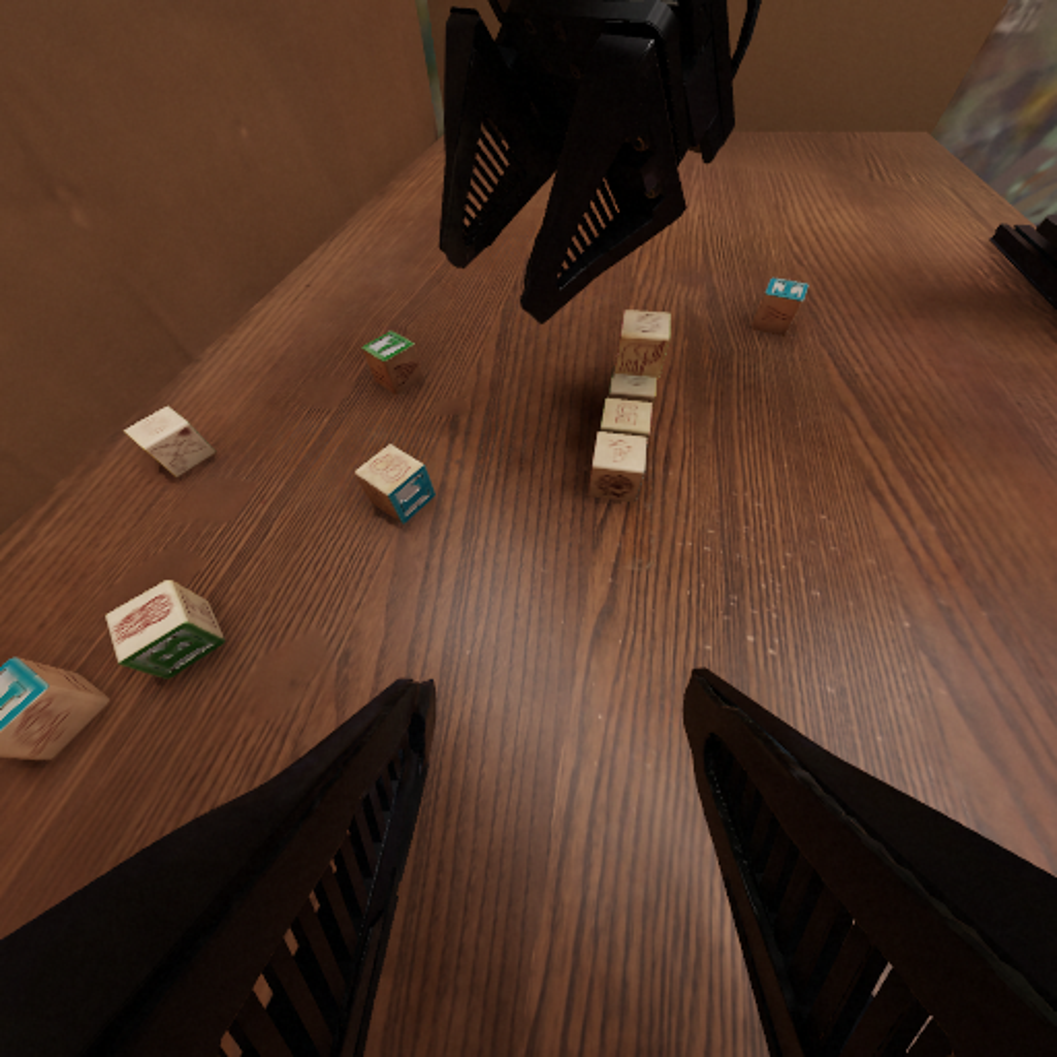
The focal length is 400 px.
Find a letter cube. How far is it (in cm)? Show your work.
Position in the image: (628, 420)
Edges: (602, 415), (650, 423)
Size in the image = √((650 - 602)² + (423 - 415)²) = 49 px
True size ≈ 3.0 cm
Depth = focal length × true size / size in the image = 400 × 3.0 / 49 = 24.5 cm
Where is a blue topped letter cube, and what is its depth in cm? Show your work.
Position in the image: (40, 727)
Edges: (48, 759), (55, 669)
Size in the image = √((55 - 48)² + (759 - 669)²) = 90 px
True size ≈ 3.9 cm
Depth = focal length × true size / size in the image = 400 × 3.9 / 90 = 17.3 cm
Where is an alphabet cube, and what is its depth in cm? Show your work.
Position in the image: (174, 626)
Edges: (141, 594), (183, 668)
Size in the image = √((183 - 141)² + (668 - 594)²) = 85 px
True size ≈ 4.2 cm
Depth = focal length × true size / size in the image = 400 × 4.2 / 85 = 19.8 cm
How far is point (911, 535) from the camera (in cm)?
23.3
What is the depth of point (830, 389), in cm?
30.6
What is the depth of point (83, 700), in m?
0.19
